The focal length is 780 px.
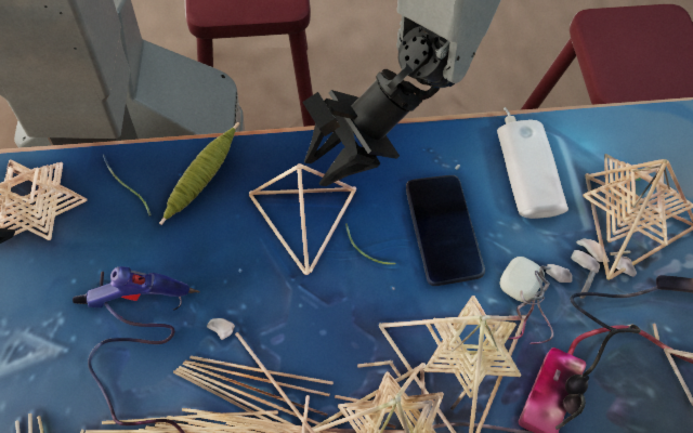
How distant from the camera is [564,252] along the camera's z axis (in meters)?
1.117

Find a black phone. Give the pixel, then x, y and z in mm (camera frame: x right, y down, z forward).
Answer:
(447, 241), at (143, 36, 1105)

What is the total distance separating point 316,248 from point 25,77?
1.785 ft

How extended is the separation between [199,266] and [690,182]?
2.423 feet

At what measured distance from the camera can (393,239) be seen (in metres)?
1.114

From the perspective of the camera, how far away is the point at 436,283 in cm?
107.8

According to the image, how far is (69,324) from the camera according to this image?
1036mm

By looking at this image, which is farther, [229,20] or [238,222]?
[229,20]

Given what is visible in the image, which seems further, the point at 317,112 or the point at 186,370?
the point at 186,370

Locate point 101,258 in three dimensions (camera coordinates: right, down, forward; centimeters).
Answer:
(-33.9, 5.8, 108.1)

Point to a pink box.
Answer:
(543, 416)

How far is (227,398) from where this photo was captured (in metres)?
0.997

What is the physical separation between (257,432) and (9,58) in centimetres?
67.8

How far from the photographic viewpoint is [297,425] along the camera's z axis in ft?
3.226

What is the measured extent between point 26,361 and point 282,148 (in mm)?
459

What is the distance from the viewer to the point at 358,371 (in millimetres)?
1025

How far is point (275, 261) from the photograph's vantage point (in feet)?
3.579

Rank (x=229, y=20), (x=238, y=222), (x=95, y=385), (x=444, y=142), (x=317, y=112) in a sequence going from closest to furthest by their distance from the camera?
(x=317, y=112) → (x=95, y=385) → (x=238, y=222) → (x=444, y=142) → (x=229, y=20)

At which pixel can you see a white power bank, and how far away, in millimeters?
(530, 174), 1137 millimeters

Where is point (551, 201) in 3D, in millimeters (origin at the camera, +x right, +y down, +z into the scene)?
(294, -21, 1119)

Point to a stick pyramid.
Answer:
(353, 189)
